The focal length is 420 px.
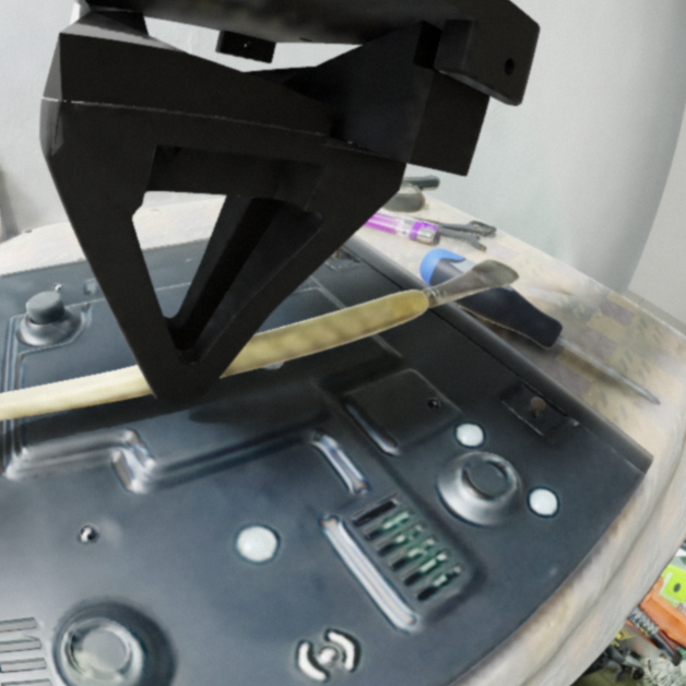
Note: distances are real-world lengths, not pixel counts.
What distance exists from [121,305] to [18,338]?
9.1 cm

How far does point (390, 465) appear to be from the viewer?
112mm

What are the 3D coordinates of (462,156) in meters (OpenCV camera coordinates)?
(0.020, -0.029, 0.062)

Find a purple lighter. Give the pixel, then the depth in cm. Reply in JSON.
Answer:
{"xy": [418, 231], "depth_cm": 31.6}

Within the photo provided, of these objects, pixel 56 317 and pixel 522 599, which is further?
pixel 56 317

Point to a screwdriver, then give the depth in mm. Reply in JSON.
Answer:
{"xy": [498, 311], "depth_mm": 227}

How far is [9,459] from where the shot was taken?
0.287ft

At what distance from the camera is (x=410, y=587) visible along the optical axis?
0.08 metres

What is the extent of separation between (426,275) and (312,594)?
199mm

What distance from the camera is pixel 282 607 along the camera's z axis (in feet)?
0.26

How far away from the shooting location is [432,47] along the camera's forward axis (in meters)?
0.05

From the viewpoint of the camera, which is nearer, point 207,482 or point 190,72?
point 190,72

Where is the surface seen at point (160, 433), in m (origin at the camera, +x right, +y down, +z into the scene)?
(-0.049, 0.026, 0.106)

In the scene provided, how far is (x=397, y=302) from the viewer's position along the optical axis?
0.471 ft

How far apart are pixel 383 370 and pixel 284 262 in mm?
70

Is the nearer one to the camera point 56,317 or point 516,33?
point 516,33

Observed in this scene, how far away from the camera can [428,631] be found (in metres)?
0.08

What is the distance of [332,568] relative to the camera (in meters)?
0.09

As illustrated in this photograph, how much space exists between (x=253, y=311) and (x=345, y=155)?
0.141 feet
